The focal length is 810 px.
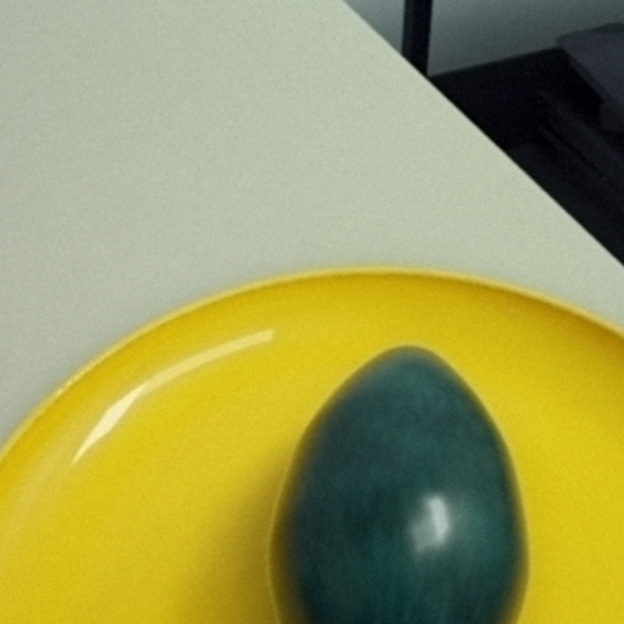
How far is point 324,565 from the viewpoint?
147 millimetres

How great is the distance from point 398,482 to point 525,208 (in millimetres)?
189

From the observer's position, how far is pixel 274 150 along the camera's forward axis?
0.34 metres

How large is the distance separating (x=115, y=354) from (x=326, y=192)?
125 mm

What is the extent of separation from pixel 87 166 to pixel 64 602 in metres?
0.20

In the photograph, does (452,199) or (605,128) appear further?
(605,128)

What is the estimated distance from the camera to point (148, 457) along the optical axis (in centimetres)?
22.2

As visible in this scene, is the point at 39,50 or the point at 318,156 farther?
the point at 39,50

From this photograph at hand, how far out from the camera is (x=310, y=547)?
150 mm

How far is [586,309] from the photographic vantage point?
269mm

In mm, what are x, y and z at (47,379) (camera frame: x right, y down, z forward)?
(-81, 20, 252)

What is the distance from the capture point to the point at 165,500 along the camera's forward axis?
212 mm

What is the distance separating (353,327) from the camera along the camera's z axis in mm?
251

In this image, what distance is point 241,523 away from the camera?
20.7 cm

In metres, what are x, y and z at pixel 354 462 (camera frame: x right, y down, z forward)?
(0.008, 0.029, 0.155)

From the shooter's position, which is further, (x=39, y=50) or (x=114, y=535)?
(x=39, y=50)

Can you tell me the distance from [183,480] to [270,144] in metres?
0.17
